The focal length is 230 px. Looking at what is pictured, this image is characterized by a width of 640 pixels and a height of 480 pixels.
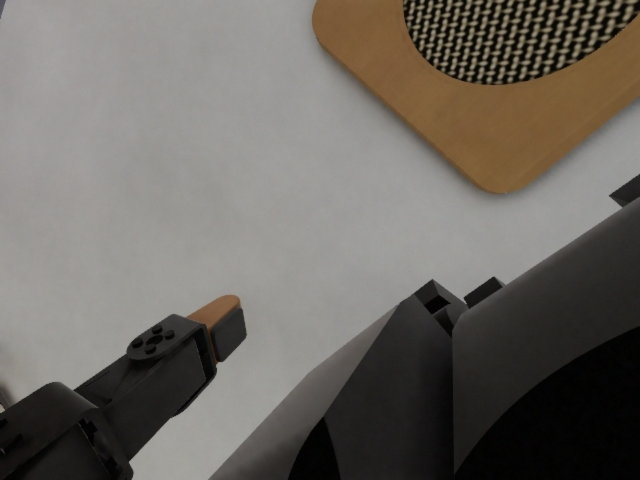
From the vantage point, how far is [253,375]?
0.592 ft

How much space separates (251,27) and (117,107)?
5.47 inches

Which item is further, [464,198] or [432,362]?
[464,198]

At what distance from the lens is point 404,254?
5.39 inches

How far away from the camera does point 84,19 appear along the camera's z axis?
202 mm

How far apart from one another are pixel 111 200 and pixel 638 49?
34.3 cm

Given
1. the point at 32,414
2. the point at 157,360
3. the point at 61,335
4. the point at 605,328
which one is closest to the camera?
the point at 605,328

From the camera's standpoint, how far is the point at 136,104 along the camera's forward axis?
192 mm

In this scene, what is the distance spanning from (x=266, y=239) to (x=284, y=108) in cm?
8.8

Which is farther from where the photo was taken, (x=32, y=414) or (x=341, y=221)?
(x=341, y=221)

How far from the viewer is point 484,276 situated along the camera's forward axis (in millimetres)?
125

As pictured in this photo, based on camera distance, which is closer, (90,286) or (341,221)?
(341,221)

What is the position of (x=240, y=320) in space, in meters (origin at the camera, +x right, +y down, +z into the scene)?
(-0.045, 0.045, 0.130)

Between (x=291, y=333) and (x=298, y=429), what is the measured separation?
0.161 m

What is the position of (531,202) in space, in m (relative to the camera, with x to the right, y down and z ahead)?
(0.105, -0.019, 0.116)

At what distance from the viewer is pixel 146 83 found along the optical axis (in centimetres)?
18.7

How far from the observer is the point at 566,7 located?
99 mm

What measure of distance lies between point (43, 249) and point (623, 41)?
1.528 feet

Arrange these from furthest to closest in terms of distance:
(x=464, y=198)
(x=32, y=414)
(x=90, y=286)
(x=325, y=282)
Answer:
(x=90, y=286), (x=325, y=282), (x=464, y=198), (x=32, y=414)

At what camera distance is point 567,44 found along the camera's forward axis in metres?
0.100

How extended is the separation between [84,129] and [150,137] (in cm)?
8.5

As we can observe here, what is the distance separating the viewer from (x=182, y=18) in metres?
0.170

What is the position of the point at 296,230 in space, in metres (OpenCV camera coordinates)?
(-0.016, -0.006, 0.157)
